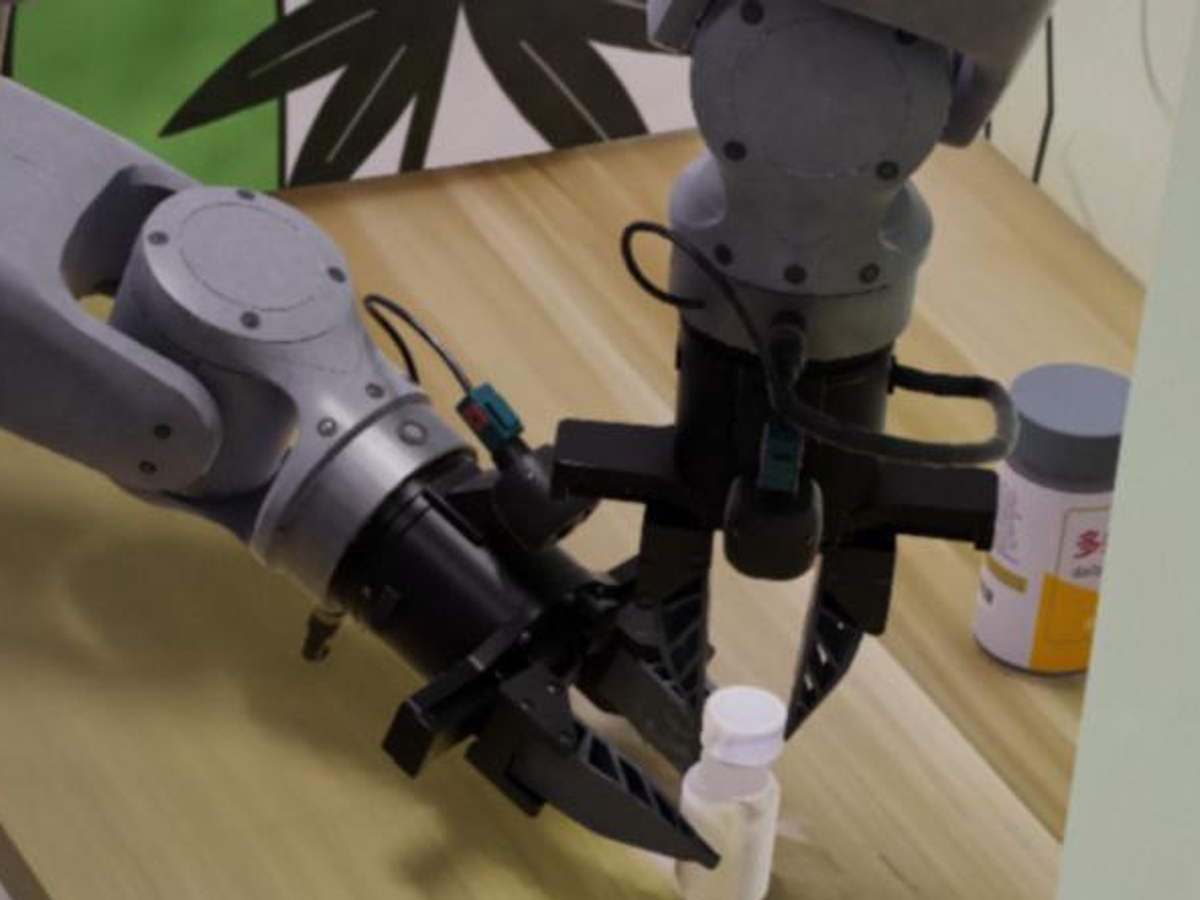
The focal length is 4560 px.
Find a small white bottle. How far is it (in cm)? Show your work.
Location: (725, 793)
Edge pixels: (692, 827), (773, 838)
Apparent span = √((773 - 692)² + (838 - 827)²) = 82 px
True span ≈ 2.8 cm
Depth = focal length · true span / apparent span = 4560 · 2.8 / 82 = 155.7 cm
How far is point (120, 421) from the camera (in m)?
1.55
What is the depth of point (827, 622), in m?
1.48
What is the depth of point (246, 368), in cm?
154.7
